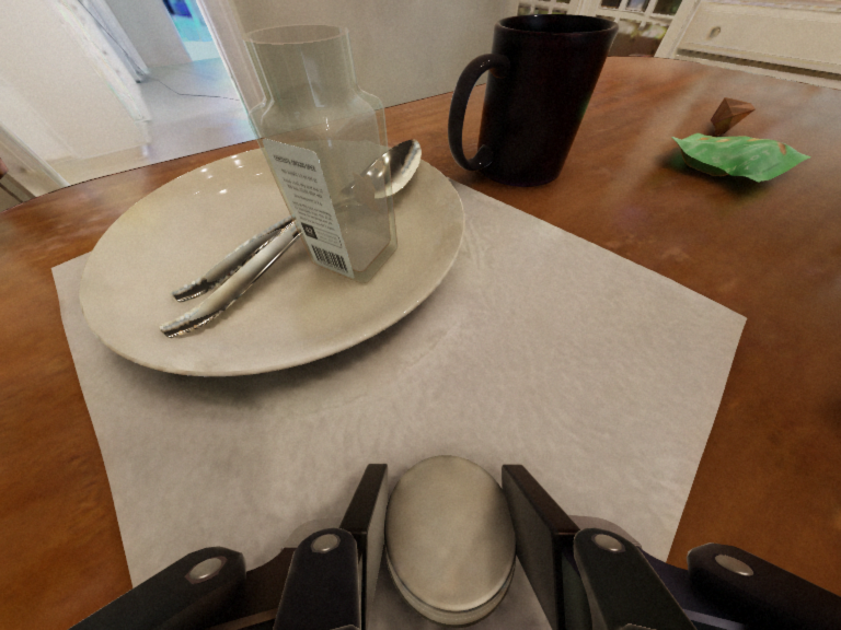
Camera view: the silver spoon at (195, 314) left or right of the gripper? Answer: left
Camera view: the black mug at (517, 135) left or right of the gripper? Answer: right
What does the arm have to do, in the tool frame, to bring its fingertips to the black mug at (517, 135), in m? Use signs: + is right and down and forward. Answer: (0.066, -0.217, 0.087)
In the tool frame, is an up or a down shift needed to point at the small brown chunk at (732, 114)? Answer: up
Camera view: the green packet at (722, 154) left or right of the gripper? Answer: right
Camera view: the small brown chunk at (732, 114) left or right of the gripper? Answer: right
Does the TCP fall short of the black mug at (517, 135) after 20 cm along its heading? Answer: No.
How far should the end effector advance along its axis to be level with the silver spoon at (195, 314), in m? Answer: 0.038
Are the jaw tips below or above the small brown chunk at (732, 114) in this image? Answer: Below.
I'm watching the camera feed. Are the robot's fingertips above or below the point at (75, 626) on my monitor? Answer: Above.
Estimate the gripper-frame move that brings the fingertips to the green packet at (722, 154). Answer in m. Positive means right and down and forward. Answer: (0.263, -0.225, 0.119)
